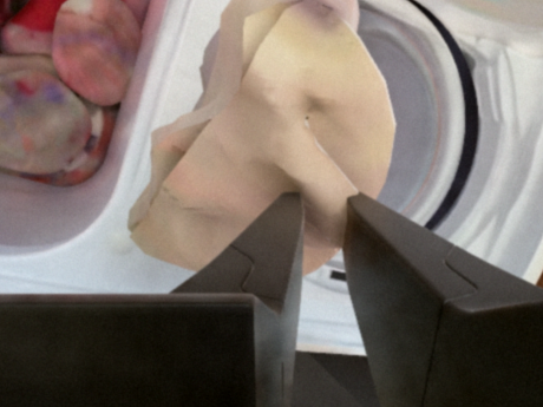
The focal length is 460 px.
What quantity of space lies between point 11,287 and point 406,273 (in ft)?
0.795

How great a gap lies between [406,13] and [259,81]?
0.310 m

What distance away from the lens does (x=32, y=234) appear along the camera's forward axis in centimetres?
30.5

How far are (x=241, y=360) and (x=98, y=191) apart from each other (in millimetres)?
429

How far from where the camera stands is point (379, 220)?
84 millimetres

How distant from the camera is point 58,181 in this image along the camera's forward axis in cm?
52.8

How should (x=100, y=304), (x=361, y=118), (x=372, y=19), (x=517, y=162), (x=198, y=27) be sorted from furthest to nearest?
(x=372, y=19)
(x=517, y=162)
(x=198, y=27)
(x=361, y=118)
(x=100, y=304)

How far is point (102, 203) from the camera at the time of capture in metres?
0.369

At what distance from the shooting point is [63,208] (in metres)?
0.403

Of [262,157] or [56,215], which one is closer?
[262,157]

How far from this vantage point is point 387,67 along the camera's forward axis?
0.454 meters

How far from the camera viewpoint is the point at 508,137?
371 millimetres

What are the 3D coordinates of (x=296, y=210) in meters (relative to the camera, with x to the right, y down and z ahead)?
(0.005, 0.001, 0.089)

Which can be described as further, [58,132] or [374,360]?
[58,132]

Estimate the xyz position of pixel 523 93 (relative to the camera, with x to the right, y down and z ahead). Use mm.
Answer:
(203, -89, 366)

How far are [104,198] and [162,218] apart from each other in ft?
0.796

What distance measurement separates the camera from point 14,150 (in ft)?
1.638
